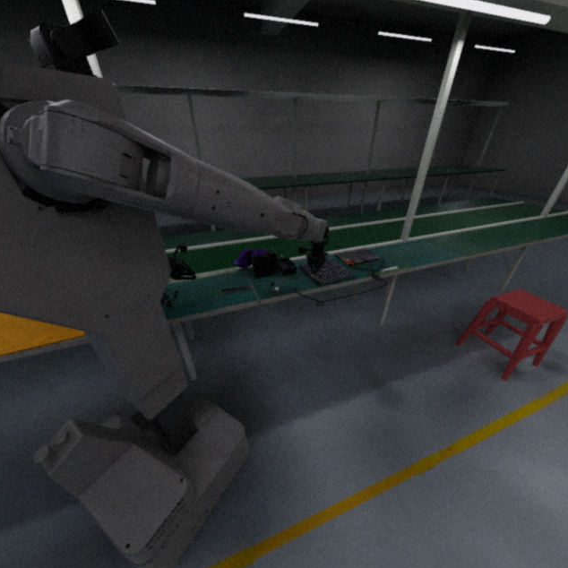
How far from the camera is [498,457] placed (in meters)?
1.156

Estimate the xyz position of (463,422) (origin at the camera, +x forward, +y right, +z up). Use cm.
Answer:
(130.0, 99.2, -77.1)

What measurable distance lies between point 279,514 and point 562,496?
1237 mm

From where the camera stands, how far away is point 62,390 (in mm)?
1482

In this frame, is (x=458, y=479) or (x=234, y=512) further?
(x=458, y=479)

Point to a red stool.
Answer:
(556, 316)

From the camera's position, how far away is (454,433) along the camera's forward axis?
4.110 ft

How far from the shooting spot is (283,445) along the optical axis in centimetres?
120.4

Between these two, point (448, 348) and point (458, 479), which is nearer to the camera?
point (458, 479)

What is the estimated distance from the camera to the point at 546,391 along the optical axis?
4.771ft

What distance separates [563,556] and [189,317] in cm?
168.6

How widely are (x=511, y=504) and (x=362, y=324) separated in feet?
3.915

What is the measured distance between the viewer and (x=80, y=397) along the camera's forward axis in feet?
4.721

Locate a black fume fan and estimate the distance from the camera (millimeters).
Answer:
(270,265), 1193 millimeters

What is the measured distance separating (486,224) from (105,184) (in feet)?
8.075

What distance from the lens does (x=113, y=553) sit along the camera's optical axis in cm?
88.7

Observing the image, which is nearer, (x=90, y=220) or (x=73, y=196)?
(x=73, y=196)

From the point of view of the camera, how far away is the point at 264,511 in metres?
0.989

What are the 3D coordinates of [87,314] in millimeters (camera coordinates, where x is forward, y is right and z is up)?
(521, -438, -72)
